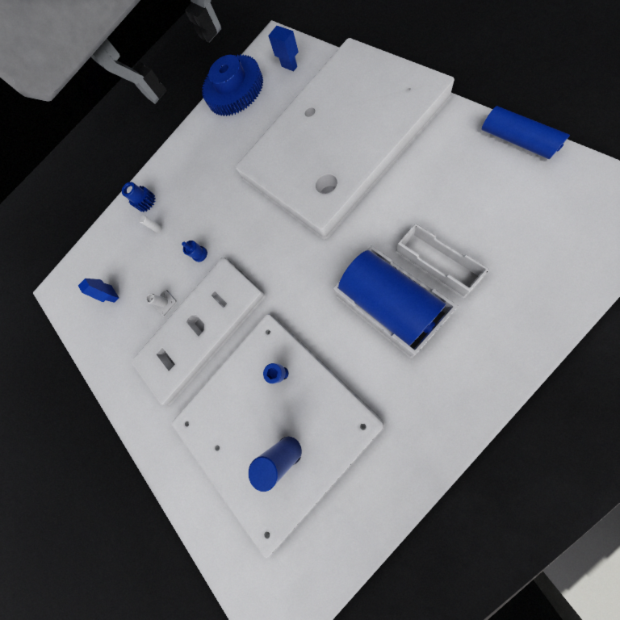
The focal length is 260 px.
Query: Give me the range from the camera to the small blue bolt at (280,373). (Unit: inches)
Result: 6.5
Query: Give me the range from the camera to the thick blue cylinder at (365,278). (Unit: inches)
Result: 6.2
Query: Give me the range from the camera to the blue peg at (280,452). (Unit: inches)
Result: 5.8
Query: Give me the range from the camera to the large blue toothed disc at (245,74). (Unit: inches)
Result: 10.1
